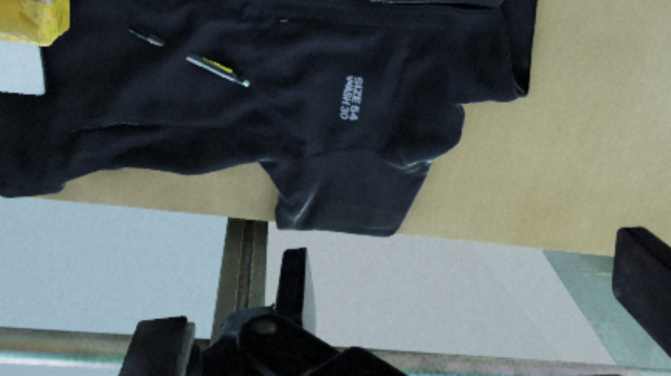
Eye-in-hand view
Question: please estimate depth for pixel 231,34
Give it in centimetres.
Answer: 61.4 centimetres

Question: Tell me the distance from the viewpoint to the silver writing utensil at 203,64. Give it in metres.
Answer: 0.618 metres

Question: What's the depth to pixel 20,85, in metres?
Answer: 0.620 metres

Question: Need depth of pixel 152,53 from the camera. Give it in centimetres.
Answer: 61.1 centimetres

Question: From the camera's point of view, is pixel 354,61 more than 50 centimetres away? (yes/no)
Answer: yes

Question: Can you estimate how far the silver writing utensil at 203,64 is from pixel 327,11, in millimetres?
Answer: 150 millimetres

